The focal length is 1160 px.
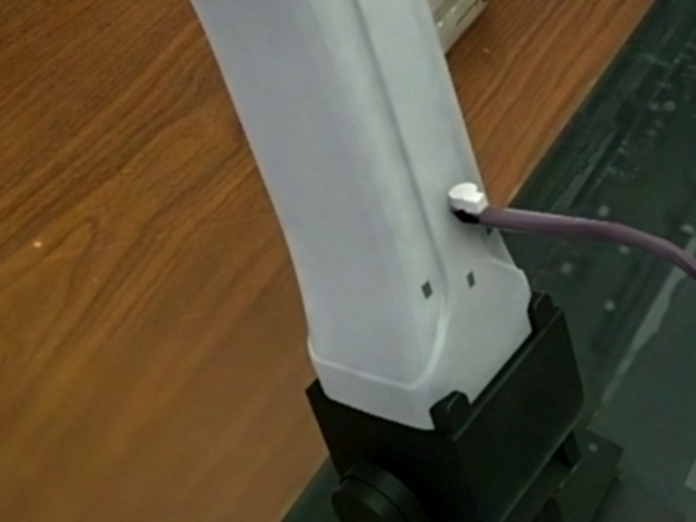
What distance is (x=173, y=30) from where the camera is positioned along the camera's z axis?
2.394 ft

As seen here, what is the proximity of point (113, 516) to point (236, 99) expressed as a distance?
0.259 metres

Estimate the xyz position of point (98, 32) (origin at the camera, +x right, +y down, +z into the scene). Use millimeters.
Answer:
(-159, -145, 723)

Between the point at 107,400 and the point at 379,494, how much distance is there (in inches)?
8.72

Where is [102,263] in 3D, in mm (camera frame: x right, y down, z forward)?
(-130, 1, 611)

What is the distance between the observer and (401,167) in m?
0.325

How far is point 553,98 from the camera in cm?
71.9

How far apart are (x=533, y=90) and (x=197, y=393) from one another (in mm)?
299

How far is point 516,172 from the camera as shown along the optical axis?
2.220 ft

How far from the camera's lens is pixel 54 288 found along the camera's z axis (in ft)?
1.962

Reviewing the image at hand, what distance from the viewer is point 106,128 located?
0.672 metres

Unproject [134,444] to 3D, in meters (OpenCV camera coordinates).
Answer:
(-0.100, 0.085, 0.547)

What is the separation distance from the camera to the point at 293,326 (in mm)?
596

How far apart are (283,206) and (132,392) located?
0.242m

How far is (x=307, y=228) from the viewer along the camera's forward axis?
351 mm

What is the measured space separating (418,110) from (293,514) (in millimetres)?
265

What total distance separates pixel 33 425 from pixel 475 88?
0.339 meters

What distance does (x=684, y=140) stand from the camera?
69.7 cm
